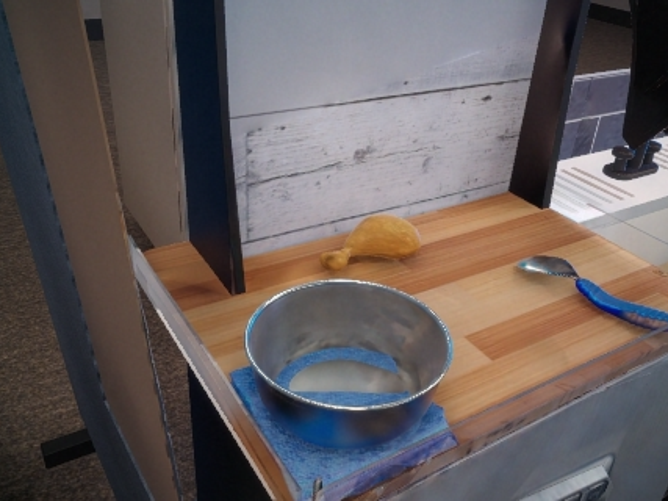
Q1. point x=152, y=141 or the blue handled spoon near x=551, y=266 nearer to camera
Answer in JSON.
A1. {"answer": "blue handled spoon near x=551, y=266"}

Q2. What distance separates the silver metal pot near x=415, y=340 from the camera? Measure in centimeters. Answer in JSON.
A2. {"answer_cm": 40.5}

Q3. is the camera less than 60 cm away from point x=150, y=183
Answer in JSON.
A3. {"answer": false}

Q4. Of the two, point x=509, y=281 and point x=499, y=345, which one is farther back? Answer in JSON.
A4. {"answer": "point x=509, y=281"}

